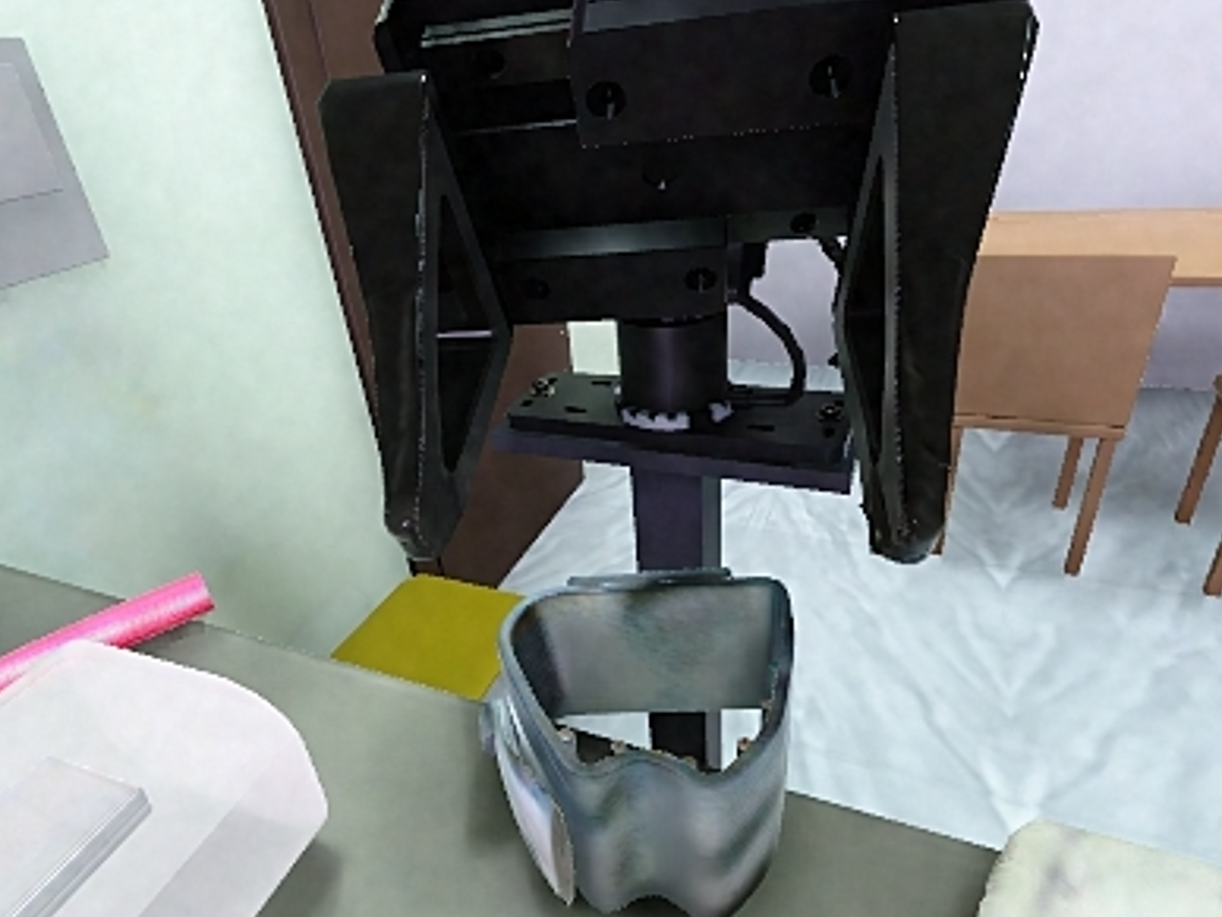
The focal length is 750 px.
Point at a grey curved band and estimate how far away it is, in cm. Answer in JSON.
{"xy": [675, 657], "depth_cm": 13.0}
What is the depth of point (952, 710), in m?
1.710
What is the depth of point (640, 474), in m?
0.450
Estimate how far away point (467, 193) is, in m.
0.141
